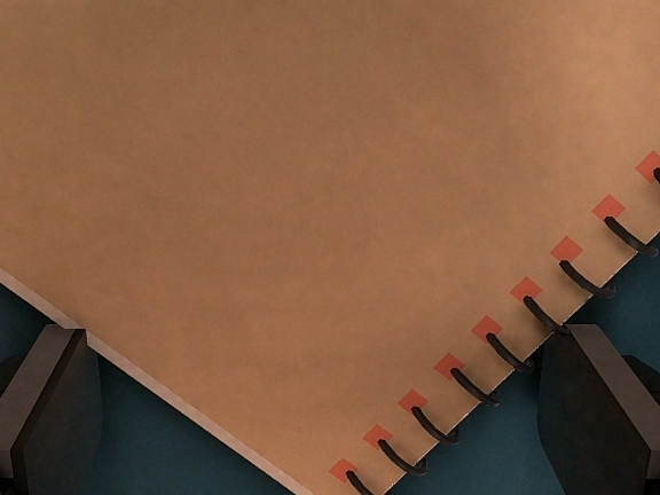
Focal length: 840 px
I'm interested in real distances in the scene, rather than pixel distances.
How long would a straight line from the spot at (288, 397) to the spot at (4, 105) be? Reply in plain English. Going straight from the spot at (288, 397) to the spot at (4, 105) covers 6.2 centimeters.
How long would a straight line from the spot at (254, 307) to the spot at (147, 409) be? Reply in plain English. Going straight from the spot at (254, 307) to the spot at (147, 409) covers 3.3 centimeters.
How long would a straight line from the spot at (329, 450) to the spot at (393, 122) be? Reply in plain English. Going straight from the spot at (329, 450) to the spot at (393, 122) covers 5.6 centimeters.
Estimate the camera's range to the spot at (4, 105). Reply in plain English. The distance from the camera to the spot at (4, 105) is 11.6 centimeters.
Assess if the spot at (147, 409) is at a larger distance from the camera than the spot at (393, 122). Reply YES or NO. YES
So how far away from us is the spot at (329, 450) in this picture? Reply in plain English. By my estimate, the spot at (329, 450) is 13.9 centimeters from the camera.
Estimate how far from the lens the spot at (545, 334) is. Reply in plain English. Measured from the camera, the spot at (545, 334) is 13.3 centimeters away.
